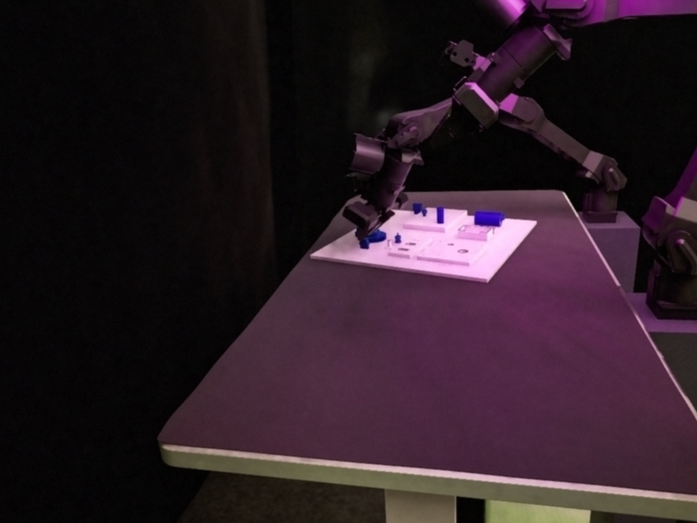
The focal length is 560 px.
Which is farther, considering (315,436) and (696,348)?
(696,348)

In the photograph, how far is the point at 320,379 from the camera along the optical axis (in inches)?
29.33

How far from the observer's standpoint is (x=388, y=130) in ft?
3.601

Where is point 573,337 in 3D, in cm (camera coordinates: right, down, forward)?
(32.0, 10.9, 80.4)

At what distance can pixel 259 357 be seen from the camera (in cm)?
81.0

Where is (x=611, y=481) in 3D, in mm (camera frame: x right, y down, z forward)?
(251, 210, 540)

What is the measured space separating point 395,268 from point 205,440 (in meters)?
0.560

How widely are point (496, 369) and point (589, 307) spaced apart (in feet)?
0.822

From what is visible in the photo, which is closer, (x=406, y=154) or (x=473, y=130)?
(x=473, y=130)

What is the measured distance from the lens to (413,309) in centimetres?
92.9

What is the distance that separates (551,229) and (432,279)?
39.7cm

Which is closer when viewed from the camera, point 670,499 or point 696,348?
point 670,499

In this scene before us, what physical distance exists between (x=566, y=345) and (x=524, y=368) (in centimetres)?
9.0

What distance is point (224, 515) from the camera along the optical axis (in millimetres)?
1654

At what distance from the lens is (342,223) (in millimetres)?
1428

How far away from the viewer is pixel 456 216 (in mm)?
1345

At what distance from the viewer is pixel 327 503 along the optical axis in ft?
5.485
